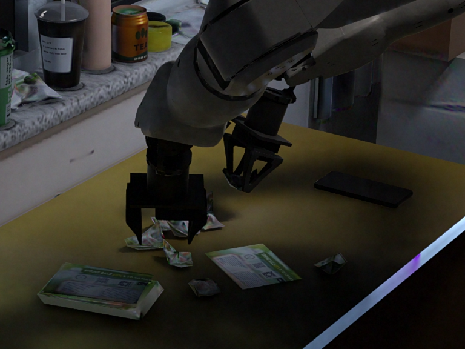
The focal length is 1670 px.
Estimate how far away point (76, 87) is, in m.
2.795
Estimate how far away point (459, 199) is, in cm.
285.2
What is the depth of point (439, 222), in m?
2.759
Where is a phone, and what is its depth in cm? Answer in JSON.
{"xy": [401, 195], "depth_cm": 283.5}
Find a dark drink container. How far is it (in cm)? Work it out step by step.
Pixel: (59, 73)
Opposite edges: (41, 53), (82, 54)
Apparent size = √((82 − 41)² + (54 − 53)²) = 41 px
True size ≈ 6.8 cm
Distance = focal length × true size / apparent size = 1670 × 6.8 / 41 = 277.0 cm
